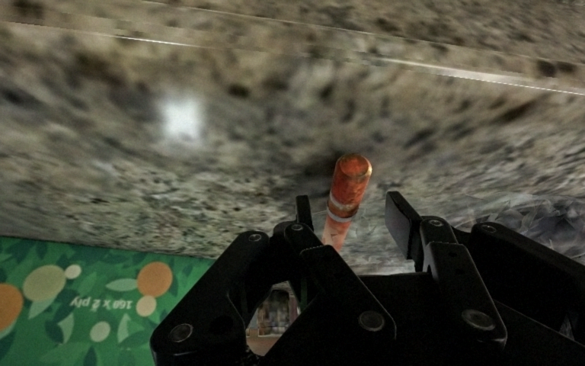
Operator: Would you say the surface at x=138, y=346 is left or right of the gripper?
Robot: left
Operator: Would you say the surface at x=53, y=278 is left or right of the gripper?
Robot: left
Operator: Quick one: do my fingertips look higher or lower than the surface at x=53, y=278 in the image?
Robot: higher
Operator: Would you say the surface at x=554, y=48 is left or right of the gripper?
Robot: right
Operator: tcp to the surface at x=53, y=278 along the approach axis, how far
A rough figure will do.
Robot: ~3 centimeters
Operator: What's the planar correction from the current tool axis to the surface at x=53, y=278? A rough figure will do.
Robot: left by 22 centimeters; down by 8 centimeters
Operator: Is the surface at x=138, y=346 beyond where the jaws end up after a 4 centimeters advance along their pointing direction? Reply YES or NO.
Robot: NO
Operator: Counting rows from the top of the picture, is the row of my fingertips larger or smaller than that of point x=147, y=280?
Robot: smaller
